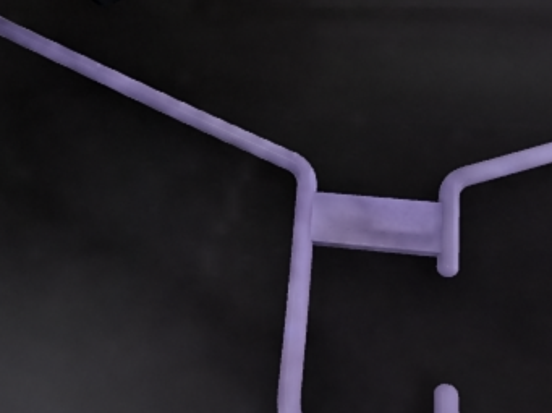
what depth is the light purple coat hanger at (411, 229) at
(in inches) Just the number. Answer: 9
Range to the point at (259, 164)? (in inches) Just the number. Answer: 11
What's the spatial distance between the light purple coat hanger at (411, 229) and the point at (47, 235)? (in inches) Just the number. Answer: 6
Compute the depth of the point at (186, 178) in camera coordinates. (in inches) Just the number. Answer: 11
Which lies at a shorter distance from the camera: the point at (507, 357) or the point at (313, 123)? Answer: point at (507, 357)
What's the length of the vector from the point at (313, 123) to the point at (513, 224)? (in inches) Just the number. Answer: 4
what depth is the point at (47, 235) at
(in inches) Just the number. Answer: 11
